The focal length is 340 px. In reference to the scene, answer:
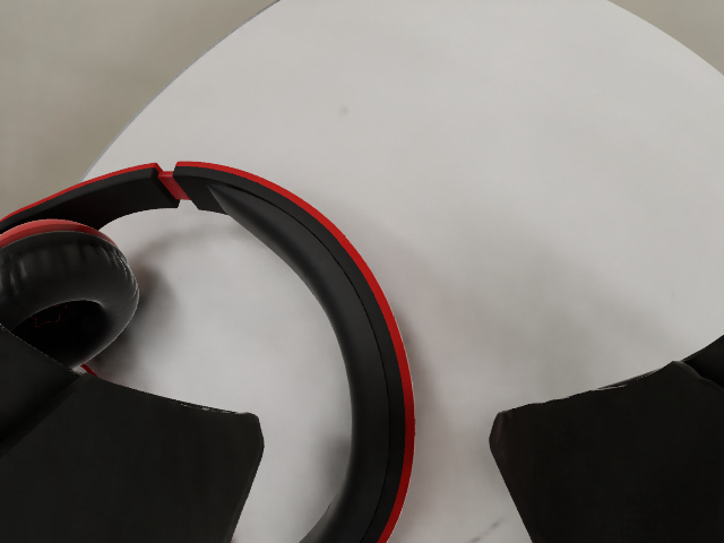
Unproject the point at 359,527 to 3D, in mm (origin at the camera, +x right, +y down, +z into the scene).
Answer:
(-1, 65, 70)

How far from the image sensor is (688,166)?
12.5 centimetres

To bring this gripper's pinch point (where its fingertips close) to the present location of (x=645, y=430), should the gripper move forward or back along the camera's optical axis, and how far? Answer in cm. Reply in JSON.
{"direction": "back", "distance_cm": 4.8}

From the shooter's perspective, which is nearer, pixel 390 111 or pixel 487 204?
pixel 487 204

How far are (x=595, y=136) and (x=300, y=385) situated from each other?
18.5 centimetres

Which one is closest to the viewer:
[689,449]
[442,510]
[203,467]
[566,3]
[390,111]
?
[689,449]

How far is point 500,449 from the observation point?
0.072 m

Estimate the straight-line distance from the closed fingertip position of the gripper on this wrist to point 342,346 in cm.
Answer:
2.0

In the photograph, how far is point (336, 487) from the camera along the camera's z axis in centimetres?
10.7

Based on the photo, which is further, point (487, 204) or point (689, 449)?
point (487, 204)

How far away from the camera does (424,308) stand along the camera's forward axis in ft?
0.411

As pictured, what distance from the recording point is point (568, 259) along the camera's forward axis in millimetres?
122

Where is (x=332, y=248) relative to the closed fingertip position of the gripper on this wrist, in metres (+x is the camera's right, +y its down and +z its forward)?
(-0.012, -0.040, 0.016)

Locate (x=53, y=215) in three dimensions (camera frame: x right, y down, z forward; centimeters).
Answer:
(-13.0, -2.4, 10.1)

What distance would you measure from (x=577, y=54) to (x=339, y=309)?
8.90 inches

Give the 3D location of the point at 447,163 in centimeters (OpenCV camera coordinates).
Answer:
(3.8, -4.9, 14.5)

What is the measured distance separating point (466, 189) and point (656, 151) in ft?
0.407

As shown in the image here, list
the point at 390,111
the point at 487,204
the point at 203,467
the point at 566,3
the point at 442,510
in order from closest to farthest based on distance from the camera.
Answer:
1. the point at 203,467
2. the point at 442,510
3. the point at 487,204
4. the point at 390,111
5. the point at 566,3

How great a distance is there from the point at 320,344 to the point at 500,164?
0.363 ft

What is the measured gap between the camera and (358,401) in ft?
0.269

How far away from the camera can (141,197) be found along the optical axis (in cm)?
11.8

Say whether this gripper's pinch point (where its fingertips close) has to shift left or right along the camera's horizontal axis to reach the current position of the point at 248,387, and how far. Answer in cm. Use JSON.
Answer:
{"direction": "left", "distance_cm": 4.9}

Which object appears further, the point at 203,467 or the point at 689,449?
the point at 203,467

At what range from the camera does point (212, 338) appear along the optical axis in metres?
0.134

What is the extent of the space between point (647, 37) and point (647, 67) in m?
0.060

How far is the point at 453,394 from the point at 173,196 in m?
0.134

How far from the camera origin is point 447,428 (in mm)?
109
